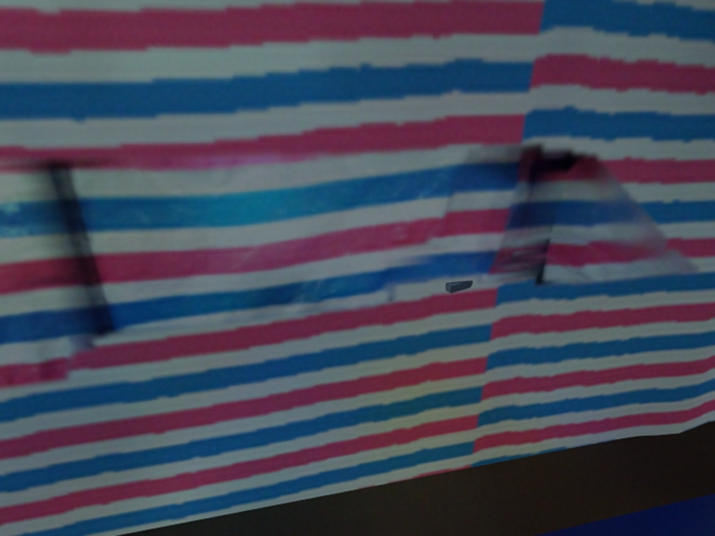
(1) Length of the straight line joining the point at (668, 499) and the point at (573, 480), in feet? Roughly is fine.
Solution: 1 ft.
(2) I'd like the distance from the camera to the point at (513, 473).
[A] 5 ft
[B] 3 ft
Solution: A
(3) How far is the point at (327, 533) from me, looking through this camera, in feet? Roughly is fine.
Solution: 4 ft.
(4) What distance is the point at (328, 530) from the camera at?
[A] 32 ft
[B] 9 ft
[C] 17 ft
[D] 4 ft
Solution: D
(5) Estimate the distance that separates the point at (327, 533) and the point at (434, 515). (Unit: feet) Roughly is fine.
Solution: 1 ft.
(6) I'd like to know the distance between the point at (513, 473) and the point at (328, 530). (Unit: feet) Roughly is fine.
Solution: 2 ft.
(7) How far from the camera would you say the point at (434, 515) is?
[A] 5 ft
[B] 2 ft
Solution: A
